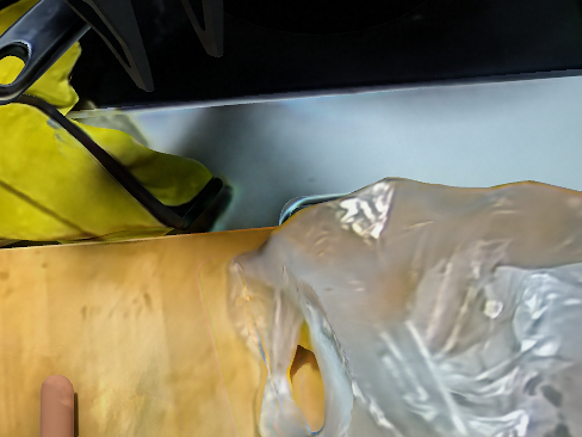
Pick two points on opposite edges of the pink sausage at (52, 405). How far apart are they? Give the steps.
Actual size: about 1.8 cm
Edge pixels: (40, 405), (73, 405)
Size in the image = 73 - 40 = 33 px
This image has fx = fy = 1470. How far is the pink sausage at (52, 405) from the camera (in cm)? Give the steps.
Distance from the camera = focal length * actual size / size in the image = 1470 * 1.8 / 33 = 80.2 cm
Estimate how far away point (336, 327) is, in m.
0.750
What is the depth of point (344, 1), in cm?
101.0
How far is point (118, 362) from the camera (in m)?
0.841
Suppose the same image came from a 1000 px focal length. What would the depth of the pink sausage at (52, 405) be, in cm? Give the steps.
Distance from the camera = focal length * actual size / size in the image = 1000 * 1.8 / 33 = 54.5 cm
